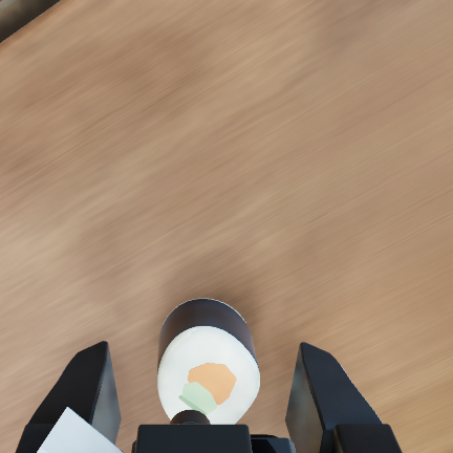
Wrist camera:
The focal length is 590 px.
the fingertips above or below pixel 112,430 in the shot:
above
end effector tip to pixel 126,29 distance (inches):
4.0
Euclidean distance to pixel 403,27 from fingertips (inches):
4.5
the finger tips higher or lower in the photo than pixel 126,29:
lower
